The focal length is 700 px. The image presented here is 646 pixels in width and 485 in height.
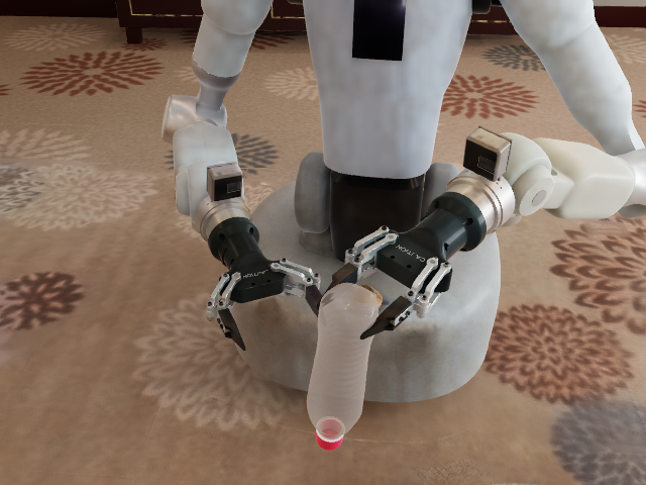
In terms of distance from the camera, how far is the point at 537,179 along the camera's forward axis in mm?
771

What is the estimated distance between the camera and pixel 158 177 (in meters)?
2.14

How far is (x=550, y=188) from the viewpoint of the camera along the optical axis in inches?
31.29

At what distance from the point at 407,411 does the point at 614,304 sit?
0.60 metres

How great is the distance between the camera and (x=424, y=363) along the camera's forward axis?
46.44 inches

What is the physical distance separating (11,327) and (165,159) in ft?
2.87

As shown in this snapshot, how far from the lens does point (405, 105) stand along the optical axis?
3.304 feet

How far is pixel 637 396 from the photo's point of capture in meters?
1.34

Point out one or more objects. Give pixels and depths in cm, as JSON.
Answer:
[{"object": "translucent plastic bottle", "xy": [331, 392], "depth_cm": 69.7}]

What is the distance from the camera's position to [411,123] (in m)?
1.02

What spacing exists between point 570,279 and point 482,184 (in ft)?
3.38

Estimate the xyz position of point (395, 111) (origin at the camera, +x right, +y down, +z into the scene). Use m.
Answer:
(0.105, -0.190, 1.014)

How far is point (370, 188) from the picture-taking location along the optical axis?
111.8cm

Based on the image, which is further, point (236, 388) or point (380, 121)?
point (236, 388)

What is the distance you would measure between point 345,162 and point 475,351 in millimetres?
425

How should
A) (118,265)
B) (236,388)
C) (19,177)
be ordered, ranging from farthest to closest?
(19,177) → (118,265) → (236,388)

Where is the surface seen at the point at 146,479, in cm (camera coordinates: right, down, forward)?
(-29.7, 40.0, 117.6)

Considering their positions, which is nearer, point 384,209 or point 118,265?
point 384,209
